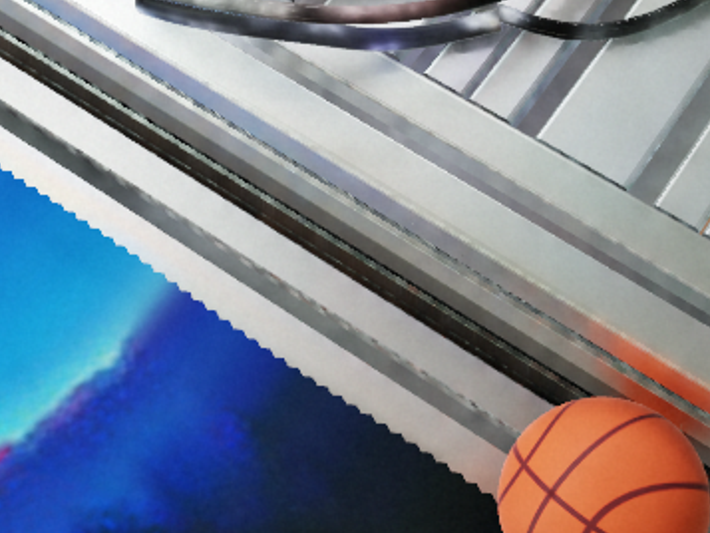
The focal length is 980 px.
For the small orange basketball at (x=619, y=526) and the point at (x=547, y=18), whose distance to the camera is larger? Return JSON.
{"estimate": "point at (x=547, y=18)"}
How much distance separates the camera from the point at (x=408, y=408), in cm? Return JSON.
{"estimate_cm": 33.4}
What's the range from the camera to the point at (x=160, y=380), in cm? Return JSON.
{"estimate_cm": 34.2}
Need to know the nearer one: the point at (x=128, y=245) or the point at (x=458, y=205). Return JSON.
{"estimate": "point at (x=458, y=205)"}
